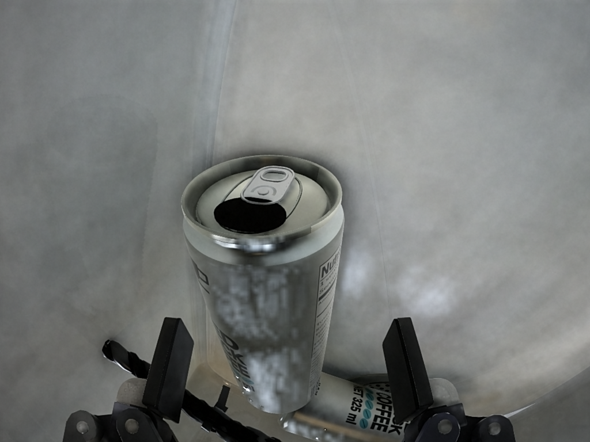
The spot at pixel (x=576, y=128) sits 13.8 cm from the gripper's fingertips.
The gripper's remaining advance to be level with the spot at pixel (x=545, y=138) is 1.2 cm.
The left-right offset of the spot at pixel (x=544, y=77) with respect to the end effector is 8.8 cm right.
